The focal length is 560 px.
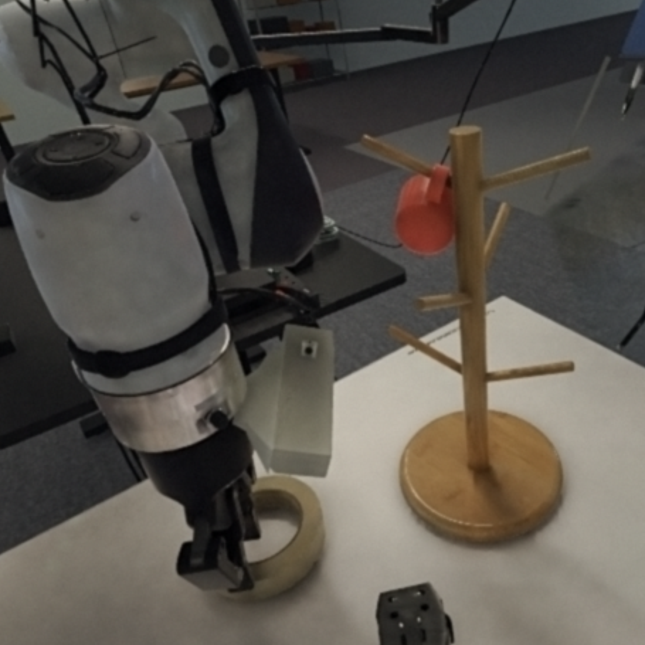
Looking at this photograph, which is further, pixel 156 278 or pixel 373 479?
pixel 373 479

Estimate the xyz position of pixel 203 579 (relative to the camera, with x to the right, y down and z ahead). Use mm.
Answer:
(-77, 173, 403)

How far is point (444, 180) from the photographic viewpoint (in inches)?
15.69

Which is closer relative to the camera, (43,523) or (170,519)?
(170,519)

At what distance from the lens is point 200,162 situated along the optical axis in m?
0.379

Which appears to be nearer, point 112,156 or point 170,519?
point 112,156

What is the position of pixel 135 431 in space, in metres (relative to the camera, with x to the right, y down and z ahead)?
(-0.108, 0.064, 0.358)

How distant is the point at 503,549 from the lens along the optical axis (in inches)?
19.12

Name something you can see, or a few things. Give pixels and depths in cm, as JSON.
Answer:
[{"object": "red orange cup", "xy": [428, 200], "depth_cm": 41.4}, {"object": "travel adapter", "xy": [410, 615], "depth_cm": 40.7}]

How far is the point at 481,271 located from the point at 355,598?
0.295 m

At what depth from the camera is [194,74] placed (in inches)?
18.49

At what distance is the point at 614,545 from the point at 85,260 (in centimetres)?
46.5

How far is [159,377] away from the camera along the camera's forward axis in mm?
336

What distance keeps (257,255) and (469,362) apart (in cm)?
20.4

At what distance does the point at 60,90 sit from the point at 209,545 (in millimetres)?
607

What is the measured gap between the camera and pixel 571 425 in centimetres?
58.5

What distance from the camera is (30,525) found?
65.44 inches

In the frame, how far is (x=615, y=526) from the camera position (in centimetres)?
47.7
